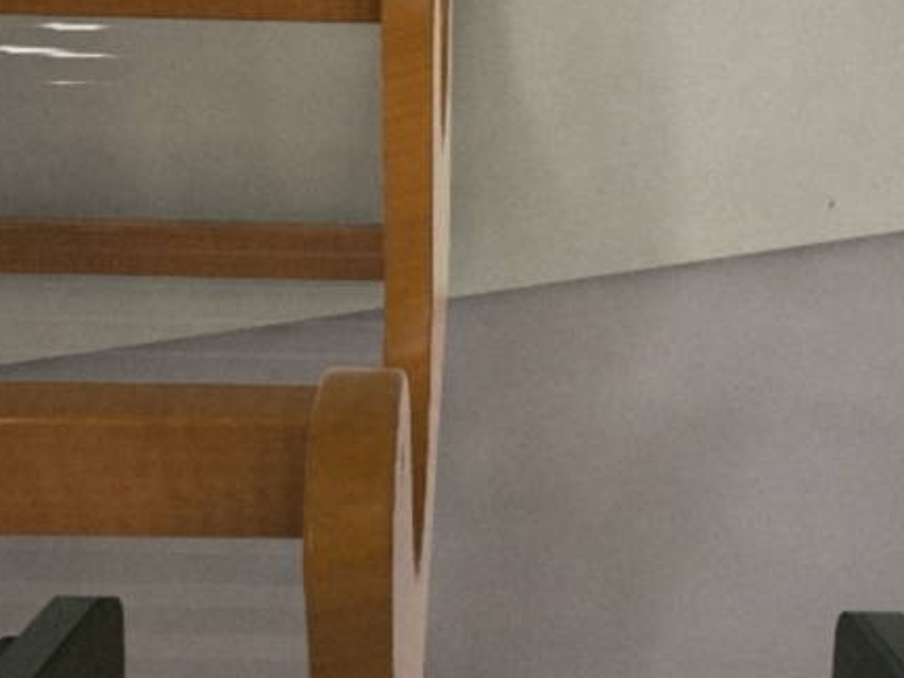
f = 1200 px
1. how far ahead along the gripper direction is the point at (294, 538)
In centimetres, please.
~1.7 centimetres.
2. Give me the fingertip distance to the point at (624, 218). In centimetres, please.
~32.5 centimetres.
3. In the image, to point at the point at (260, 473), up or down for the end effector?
Up.
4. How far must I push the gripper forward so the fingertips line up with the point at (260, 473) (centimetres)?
~1.3 centimetres.
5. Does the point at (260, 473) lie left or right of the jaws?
Left.
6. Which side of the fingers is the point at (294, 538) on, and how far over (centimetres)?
Left 2.6 centimetres.
